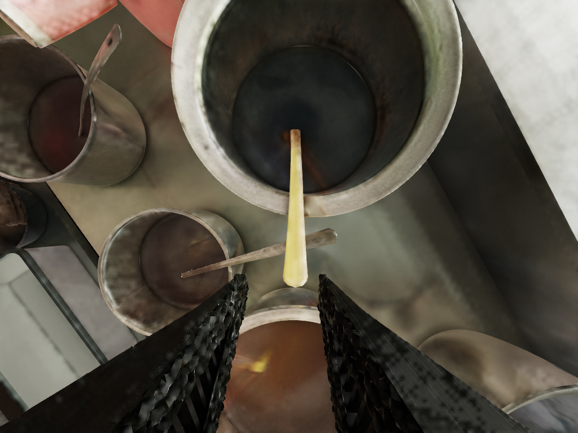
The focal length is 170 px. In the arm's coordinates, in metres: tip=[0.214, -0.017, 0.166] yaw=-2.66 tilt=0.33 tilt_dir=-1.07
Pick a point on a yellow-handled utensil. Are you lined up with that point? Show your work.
Yellow-handled utensil: pixel (291, 274)
Going straight down, the gripper lands at: (285, 244)
Error right in the picture ≈ 0.006 m
Error up in the picture ≈ -0.009 m
Picture right, in the arm's axes = (cos(yaw), sin(yaw)) = (cos(-2.66), sin(-2.66)) = (-0.886, -0.463)
Picture up, in the arm's axes = (-sin(yaw), cos(yaw)) = (0.463, -0.886)
Move = error right × picture right + error up × picture up = 0.006 × (-0.886, -0.463) + (-0.009) × (0.463, -0.886) = (-0.009, 0.005) m
Target = tip + move = (0.214, -0.017) + (-0.009, 0.005) = (0.205, -0.012) m
Distance to move = √((-0.009)² + 0.005²) = 0.010 m
Lined up (within 0.02 m)? 0.010 < 0.02, so yes
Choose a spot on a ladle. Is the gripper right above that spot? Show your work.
Ladle: pixel (276, 250)
Going straight down, the gripper lands at: (285, 244)
Error right in the picture ≈ -0.011 m
Error up in the picture ≈ -0.008 m
Picture right, in the arm's axes = (cos(yaw), sin(yaw)) = (cos(-2.66), sin(-2.66)) = (-0.886, -0.463)
Picture up, in the arm's axes = (-sin(yaw), cos(yaw)) = (0.463, -0.886)
Move = error right × picture right + error up × picture up = -0.011 × (-0.886, -0.463) + (-0.008) × (0.463, -0.886) = (0.006, 0.012) m
Target = tip + move = (0.214, -0.017) + (0.006, 0.012) = (0.220, -0.005) m
Distance to move = √(0.006² + 0.012²) = 0.013 m
Lined up (within 0.02 m)? 0.013 < 0.02, so yes
